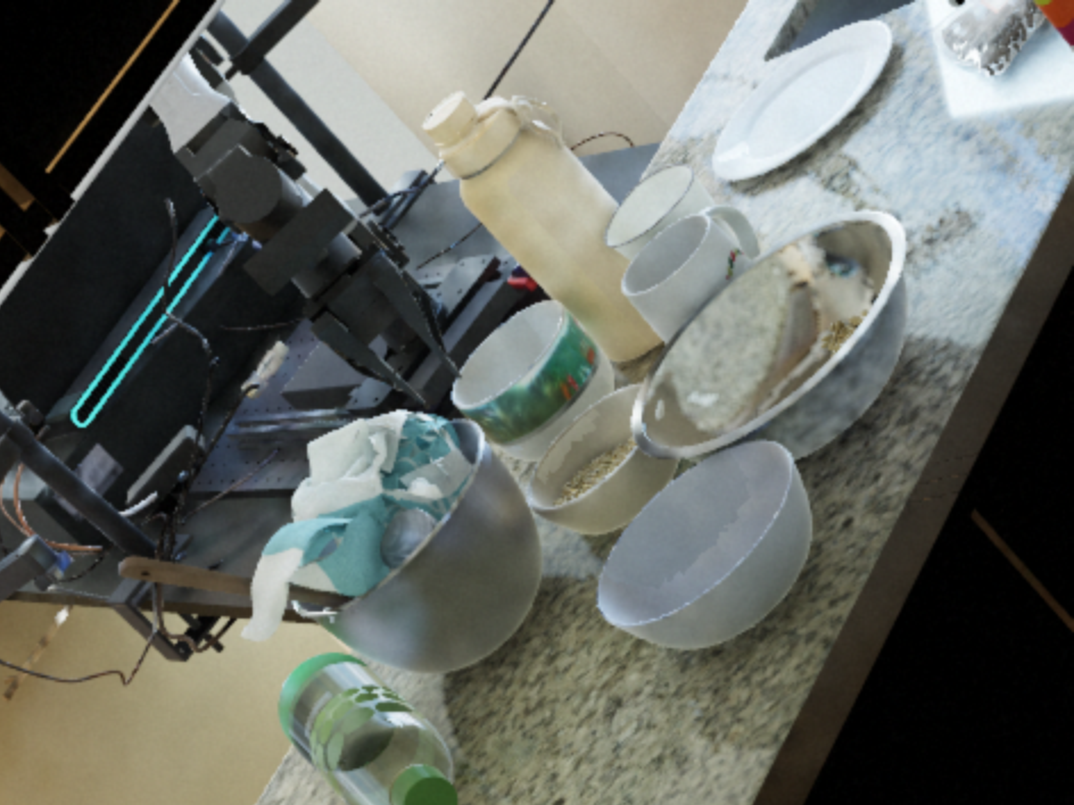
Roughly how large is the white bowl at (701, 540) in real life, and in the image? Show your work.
Real span ≈ 15.4 cm
Opposite edges: (633, 634), (797, 471)
Apparent span = √((797 − 633)² + (634 − 471)²) = 231 px
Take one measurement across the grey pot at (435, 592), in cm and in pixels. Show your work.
Real span ≈ 17.1 cm
Opposite edges: (367, 657), (518, 486)
Apparent span = √((518 − 367)² + (657 − 486)²) = 228 px
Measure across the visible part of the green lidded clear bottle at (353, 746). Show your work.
Real span ≈ 8.2 cm
Opposite edges: (323, 777), (402, 698)
Apparent span = √((402 − 323)² + (777 − 698)²) = 112 px
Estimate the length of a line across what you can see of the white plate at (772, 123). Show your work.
Real span ≈ 19.1 cm
Opposite edges: (723, 179), (880, 22)
Apparent span = √((880 − 723)² + (179 − 22)²) = 222 px
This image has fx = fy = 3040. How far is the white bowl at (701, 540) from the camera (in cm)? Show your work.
Distance from the camera = focal length × real span / apparent span = 3040 × 15.4 / 231 = 202.7 cm
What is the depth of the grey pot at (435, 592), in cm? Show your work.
Distance from the camera = focal length × real span / apparent span = 3040 × 17.1 / 228 = 228.0 cm
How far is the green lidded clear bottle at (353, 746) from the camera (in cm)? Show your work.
Distance from the camera = focal length × real span / apparent span = 3040 × 8.2 / 112 = 222.6 cm
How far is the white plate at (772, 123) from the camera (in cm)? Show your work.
Distance from the camera = focal length × real span / apparent span = 3040 × 19.1 / 222 = 261.5 cm
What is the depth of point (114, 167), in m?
3.36
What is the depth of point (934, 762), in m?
2.03
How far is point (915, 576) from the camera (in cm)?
204.2
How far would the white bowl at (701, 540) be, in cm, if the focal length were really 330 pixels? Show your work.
Distance from the camera = focal length × real span / apparent span = 330 × 15.4 / 231 = 22.0 cm
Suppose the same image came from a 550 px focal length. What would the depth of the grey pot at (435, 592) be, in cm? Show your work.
Distance from the camera = focal length × real span / apparent span = 550 × 17.1 / 228 = 41.2 cm
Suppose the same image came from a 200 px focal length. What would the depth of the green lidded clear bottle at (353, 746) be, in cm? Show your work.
Distance from the camera = focal length × real span / apparent span = 200 × 8.2 / 112 = 14.6 cm
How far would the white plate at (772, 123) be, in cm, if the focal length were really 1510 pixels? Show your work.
Distance from the camera = focal length × real span / apparent span = 1510 × 19.1 / 222 = 129.9 cm
